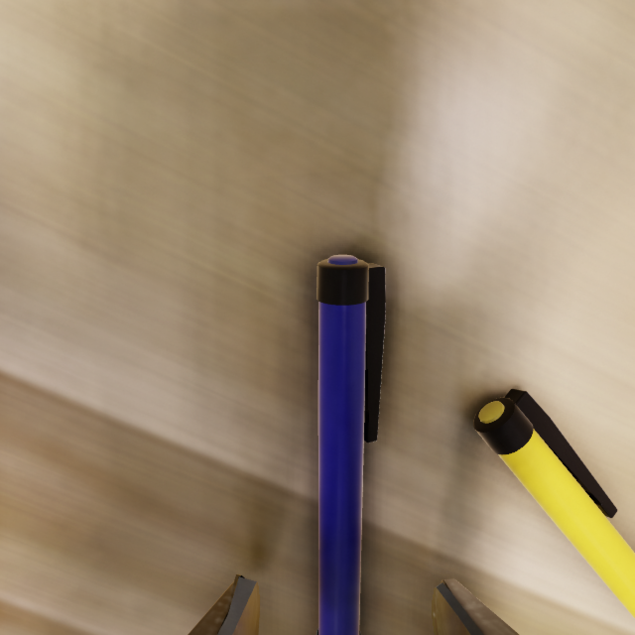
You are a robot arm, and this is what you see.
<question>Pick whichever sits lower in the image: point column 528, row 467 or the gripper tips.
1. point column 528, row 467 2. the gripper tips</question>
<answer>2</answer>
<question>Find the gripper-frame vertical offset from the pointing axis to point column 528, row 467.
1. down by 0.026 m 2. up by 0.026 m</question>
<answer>2</answer>
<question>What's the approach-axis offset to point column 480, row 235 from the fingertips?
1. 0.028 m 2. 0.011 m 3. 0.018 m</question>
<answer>1</answer>
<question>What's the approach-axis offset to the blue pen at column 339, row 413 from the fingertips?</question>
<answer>0.010 m</answer>
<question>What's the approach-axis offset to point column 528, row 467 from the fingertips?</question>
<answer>0.007 m</answer>
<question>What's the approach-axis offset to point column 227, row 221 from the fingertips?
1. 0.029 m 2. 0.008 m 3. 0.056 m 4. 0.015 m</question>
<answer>1</answer>
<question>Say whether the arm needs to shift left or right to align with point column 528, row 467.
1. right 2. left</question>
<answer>1</answer>
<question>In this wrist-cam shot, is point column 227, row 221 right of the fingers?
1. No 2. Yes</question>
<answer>1</answer>
